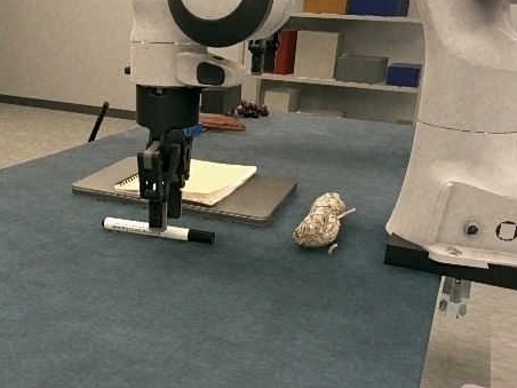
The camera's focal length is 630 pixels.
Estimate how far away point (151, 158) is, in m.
0.695
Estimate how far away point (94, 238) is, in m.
0.784
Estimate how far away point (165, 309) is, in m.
0.613
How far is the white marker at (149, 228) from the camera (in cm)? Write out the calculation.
True size ≈ 11.4 cm
Opposite edges: (101, 222), (187, 234)
Size in the image = √((187 − 101)² + (234 − 222)²) = 87 px
Distance = focal length × true size / size in the image = 630 × 11.4 / 87 = 82.6 cm
